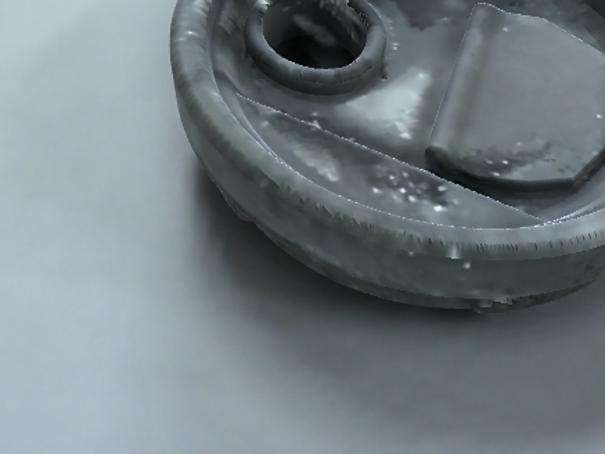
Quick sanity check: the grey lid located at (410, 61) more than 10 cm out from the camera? yes
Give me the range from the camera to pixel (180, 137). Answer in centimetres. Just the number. 19.2
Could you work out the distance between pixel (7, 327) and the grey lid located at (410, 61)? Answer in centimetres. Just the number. 7.9
